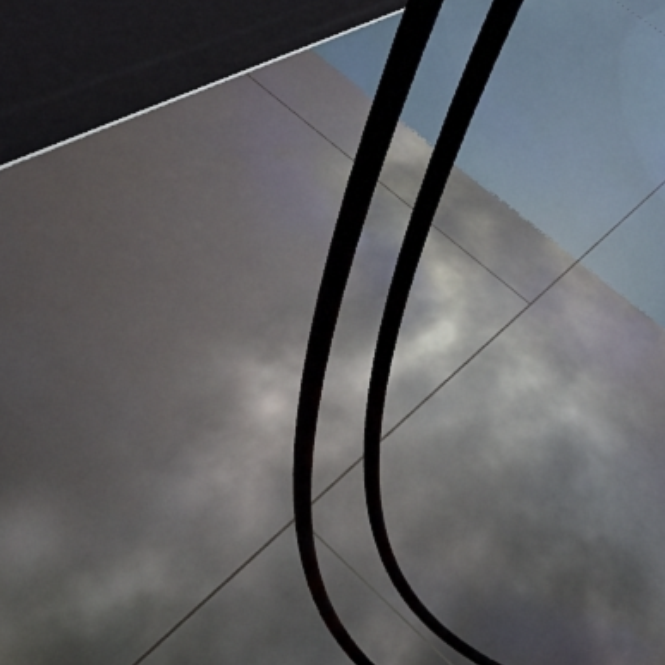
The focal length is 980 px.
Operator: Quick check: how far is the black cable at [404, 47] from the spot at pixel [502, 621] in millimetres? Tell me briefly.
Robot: 744 mm or so.
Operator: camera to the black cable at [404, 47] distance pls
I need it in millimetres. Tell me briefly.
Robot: 208 mm.
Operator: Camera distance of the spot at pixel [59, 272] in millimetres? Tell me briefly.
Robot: I'd say 939 mm.
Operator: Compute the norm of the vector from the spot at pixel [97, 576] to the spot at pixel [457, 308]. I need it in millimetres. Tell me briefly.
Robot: They're about 541 mm apart.
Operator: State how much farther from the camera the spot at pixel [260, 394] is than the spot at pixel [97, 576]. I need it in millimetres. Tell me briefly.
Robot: The gap is 181 mm.
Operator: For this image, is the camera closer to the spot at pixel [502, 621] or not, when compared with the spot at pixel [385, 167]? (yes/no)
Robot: Yes
